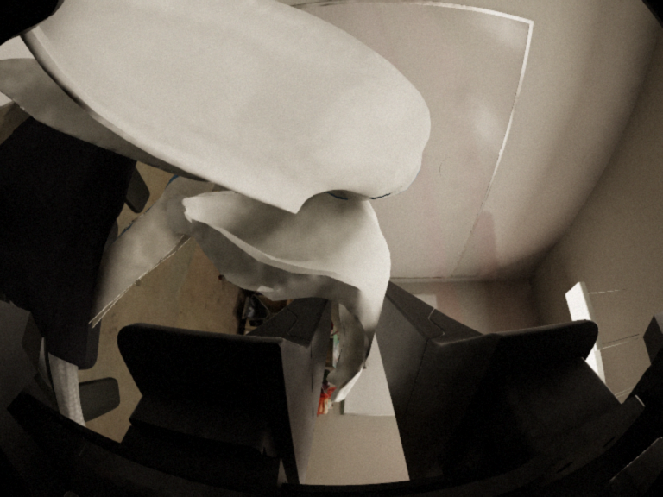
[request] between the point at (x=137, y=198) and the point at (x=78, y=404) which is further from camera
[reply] The point at (x=137, y=198)
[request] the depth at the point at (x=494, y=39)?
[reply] Approx. 93.8 cm
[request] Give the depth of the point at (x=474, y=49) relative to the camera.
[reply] Approx. 101.1 cm
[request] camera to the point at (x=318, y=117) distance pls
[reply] Approx. 2.9 cm
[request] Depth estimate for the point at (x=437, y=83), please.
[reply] Approx. 120.3 cm
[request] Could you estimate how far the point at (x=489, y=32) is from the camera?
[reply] Approx. 91.6 cm
